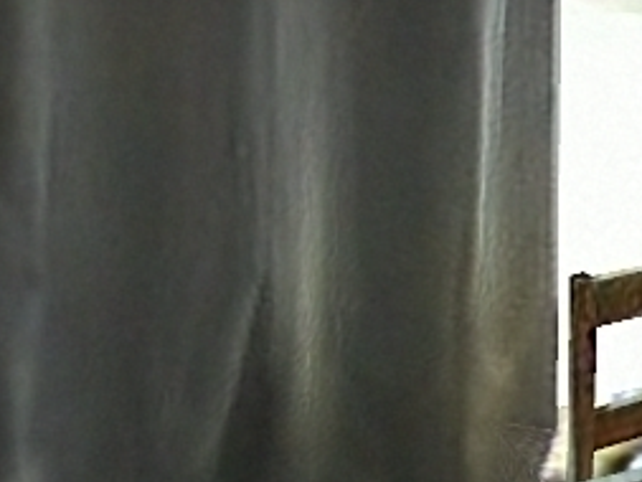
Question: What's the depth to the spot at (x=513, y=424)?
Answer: Looks like 1.69 meters.

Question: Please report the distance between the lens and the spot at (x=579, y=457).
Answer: Its depth is about 1.43 meters.

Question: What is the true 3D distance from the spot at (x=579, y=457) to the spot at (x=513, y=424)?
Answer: roughly 0.26 meters

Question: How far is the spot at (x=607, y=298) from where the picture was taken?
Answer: Close to 1.37 meters.

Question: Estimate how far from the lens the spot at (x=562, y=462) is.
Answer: Approximately 1.59 meters.

